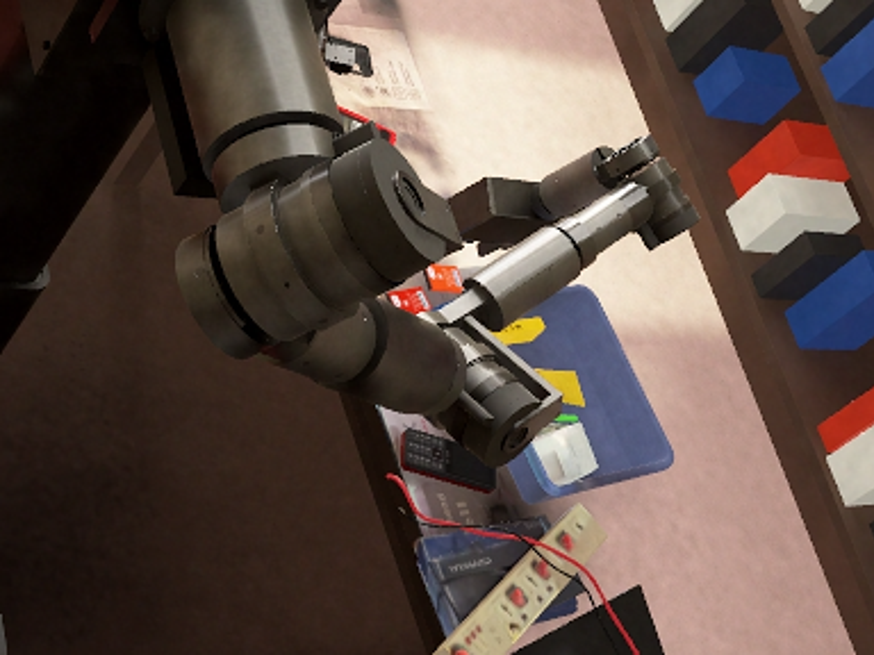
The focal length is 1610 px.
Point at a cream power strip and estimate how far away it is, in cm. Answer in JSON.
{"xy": [531, 599], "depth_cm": 163.9}
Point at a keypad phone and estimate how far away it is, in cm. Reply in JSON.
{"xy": [449, 453], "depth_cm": 173.9}
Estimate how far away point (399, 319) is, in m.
1.27
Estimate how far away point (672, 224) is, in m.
1.61
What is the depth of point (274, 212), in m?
1.06
